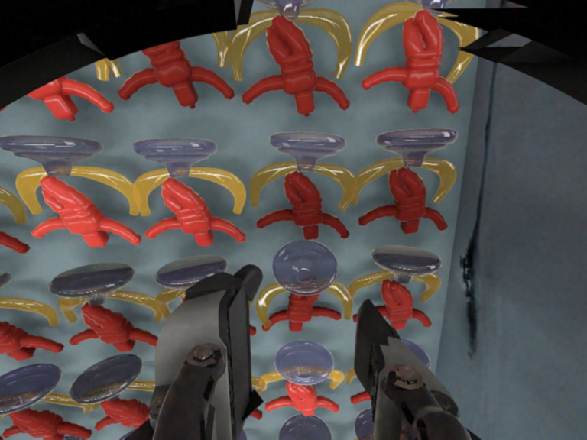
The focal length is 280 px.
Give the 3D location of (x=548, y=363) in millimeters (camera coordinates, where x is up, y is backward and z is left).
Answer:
(-65, -127, -114)

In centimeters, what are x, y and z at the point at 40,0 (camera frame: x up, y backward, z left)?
(1.0, -1.2, 1.1)

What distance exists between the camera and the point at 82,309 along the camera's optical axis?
0.153 m

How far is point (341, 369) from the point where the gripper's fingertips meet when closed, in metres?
0.106

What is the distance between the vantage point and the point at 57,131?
0.147 meters

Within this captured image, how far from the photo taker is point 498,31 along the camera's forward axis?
13 mm

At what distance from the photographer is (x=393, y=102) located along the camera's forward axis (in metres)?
0.155

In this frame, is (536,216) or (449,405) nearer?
(449,405)

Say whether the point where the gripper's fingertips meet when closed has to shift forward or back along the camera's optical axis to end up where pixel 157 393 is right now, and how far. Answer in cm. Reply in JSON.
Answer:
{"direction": "back", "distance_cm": 5.3}

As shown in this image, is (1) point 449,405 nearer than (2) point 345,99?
Yes

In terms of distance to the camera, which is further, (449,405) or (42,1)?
(449,405)

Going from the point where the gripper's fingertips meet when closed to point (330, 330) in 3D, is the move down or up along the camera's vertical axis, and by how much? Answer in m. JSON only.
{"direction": "down", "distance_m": 0.033}

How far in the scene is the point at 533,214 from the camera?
0.421 feet

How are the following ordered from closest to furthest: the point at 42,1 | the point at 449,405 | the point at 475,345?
1. the point at 42,1
2. the point at 449,405
3. the point at 475,345

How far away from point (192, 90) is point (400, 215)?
0.404ft

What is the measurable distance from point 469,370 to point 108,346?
0.235m

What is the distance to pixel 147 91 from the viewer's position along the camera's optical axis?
0.145 m

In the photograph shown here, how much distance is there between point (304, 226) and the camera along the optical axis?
0.156 meters

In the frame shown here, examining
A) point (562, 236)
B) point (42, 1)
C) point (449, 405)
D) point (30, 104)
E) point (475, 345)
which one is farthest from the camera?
point (475, 345)

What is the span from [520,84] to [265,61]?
0.120 meters

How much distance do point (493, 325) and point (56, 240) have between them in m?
0.253

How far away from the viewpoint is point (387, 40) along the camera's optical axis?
0.479 feet

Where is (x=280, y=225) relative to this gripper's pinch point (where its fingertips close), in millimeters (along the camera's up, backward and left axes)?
(41, -40, 14)

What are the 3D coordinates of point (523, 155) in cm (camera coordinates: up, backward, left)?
(3.0, -13.0, -10.6)

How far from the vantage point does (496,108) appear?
14.3 cm

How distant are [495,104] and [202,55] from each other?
14.9cm

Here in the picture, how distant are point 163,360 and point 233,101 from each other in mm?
123
